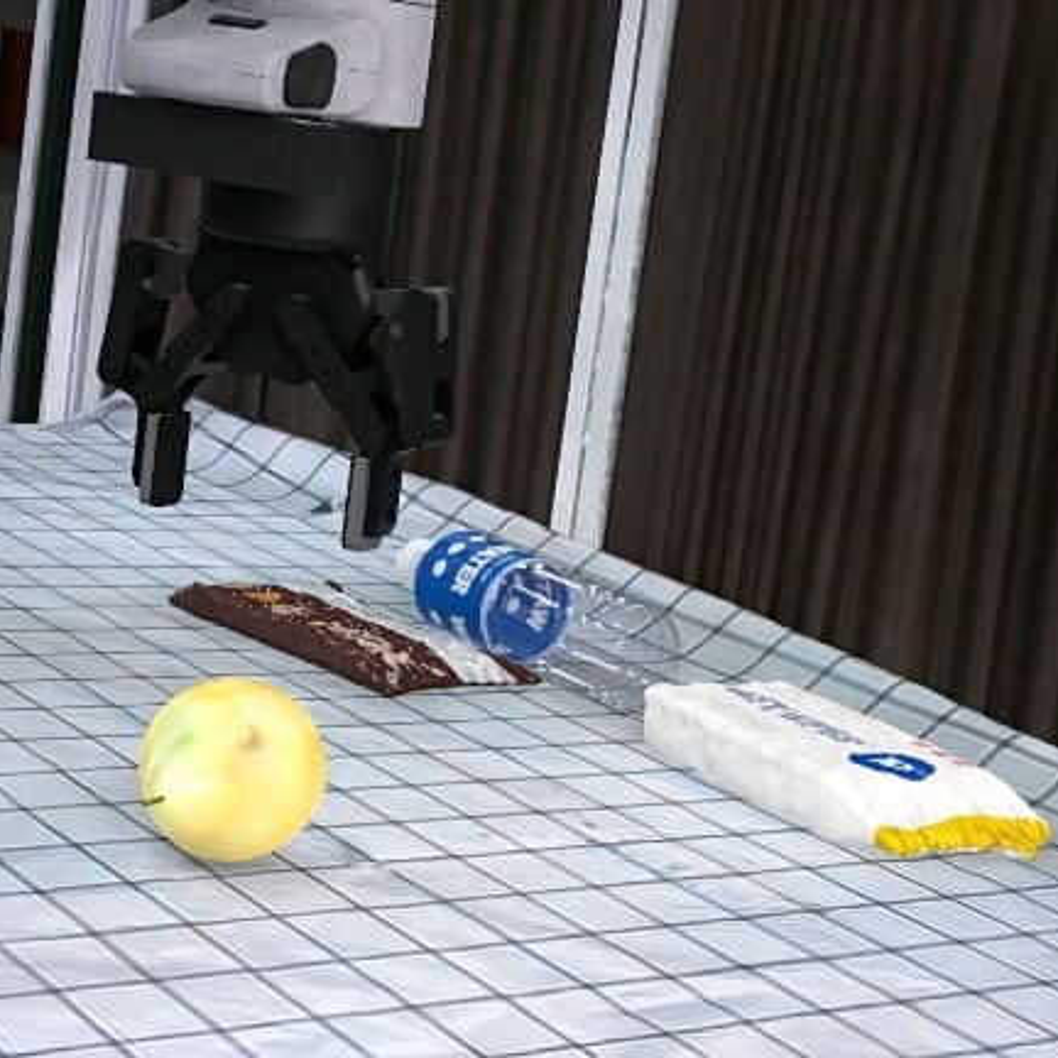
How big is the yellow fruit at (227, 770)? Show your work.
Physical span ~ 7.3 cm
Endpoints: (139, 770), (325, 770)
Span in pixels = 325 - 139 = 186 px
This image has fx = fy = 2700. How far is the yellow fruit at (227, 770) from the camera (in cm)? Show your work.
Depth = focal length * physical span / span in pixels = 2700 * 7.3 / 186 = 106.0 cm
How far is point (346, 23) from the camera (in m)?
0.986
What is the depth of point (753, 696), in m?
1.379
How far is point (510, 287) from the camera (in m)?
1.841
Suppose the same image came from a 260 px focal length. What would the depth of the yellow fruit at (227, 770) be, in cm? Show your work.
Depth = focal length * physical span / span in pixels = 260 * 7.3 / 186 = 10.2 cm
